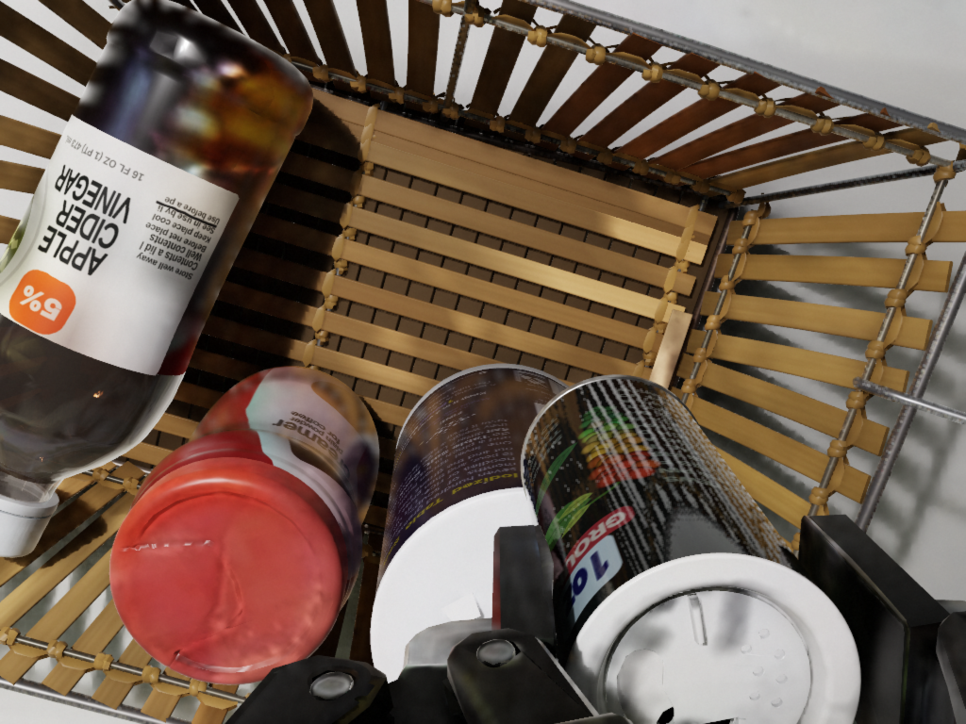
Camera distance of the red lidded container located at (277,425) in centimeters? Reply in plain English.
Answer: Depth: 32.9 centimeters.
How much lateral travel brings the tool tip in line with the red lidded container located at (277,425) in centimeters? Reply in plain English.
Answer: 8.8 centimeters left, more or less.
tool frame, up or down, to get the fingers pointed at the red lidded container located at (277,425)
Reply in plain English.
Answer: Go down.
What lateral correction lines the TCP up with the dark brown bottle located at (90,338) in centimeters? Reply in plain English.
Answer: 14.6 centimeters left, more or less.
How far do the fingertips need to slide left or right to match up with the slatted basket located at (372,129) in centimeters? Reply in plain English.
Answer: Estimate: 6.2 centimeters left.
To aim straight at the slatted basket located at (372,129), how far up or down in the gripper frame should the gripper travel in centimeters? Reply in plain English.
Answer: Move 6.1 centimeters up.
